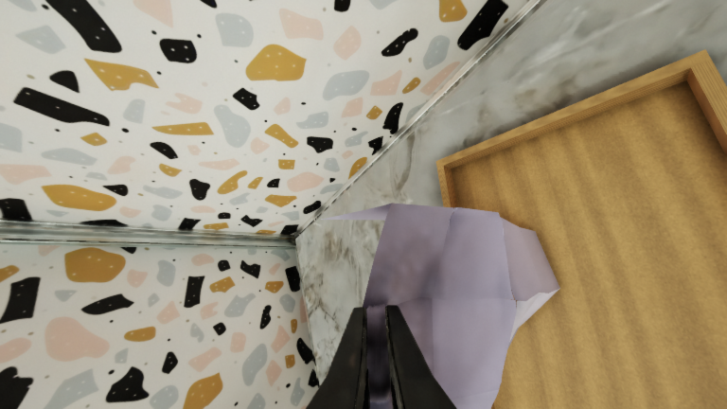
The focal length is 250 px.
Can you tell me which is farther away, the wooden tray located at (607, 101) or pixel (333, 275)? Use a full sentence.
Of the wooden tray located at (607, 101) and pixel (333, 275), the camera is farther from pixel (333, 275).

Who's farther from the camera here, pixel (465, 242) or pixel (148, 352)? Use a full sentence.
Comparing pixel (148, 352) and pixel (465, 242), the more distant object is pixel (148, 352).

please estimate depth for pixel (261, 321)
In centimetres, please. No need to be exact. Use a full sentence.
The image puts pixel (261, 321) at a depth of 48 cm.

Give me the direct distance from the wooden tray located at (607, 101) to pixel (465, 242). In centimetres, please. No need to be exact. Use a full sentence.
Between the wooden tray located at (607, 101) and pixel (465, 242), the distance is 17 cm.

What's the depth of pixel (57, 132) in this frame in centimetres? No need to be exact. Use a full sentence.
Pixel (57, 132) has a depth from the camera of 26 cm.

the depth at pixel (260, 80) in centimetres? No need to be exact. Use a full sentence.
Seen from the camera, pixel (260, 80) lies at a depth of 27 cm.

How far off is pixel (260, 80) from pixel (57, 132) in centimetres? No need to be exact. Use a full sentence.
In the real scene, pixel (57, 132) and pixel (260, 80) are separated by 21 cm, point to point.

